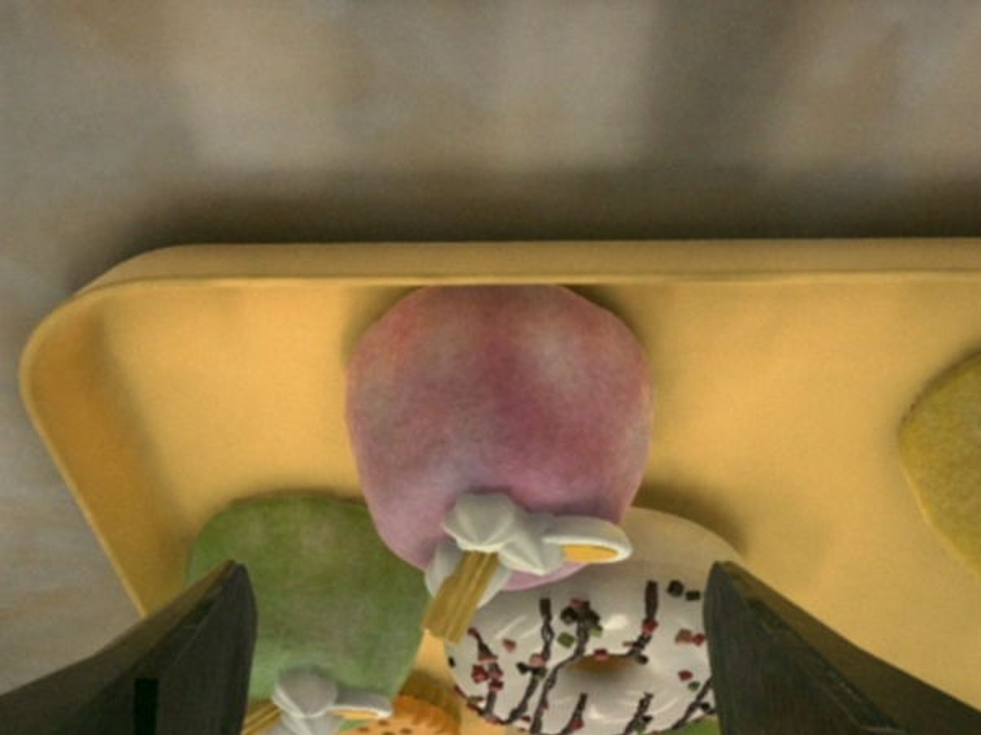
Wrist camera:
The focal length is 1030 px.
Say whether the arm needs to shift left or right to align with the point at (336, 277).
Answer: Left.
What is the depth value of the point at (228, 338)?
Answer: 17.5 cm.
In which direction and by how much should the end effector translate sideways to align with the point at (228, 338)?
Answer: Left 4.4 cm.
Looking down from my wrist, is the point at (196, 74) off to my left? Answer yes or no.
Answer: Yes.
